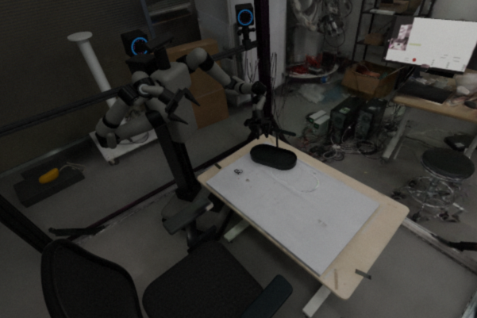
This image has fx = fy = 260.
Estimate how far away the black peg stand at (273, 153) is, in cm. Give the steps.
Actual size: about 22.7 cm
Opposite edges: (270, 167), (280, 129)
Size in pixels = sqrt((280 - 270)^2 + (167 - 129)^2) = 39 px
Depth = focal length * actual size / size in pixels = 260 * 22.7 / 39 = 151.3 cm
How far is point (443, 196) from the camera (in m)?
2.080
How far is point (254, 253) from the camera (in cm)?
181.5
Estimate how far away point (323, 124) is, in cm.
267.6
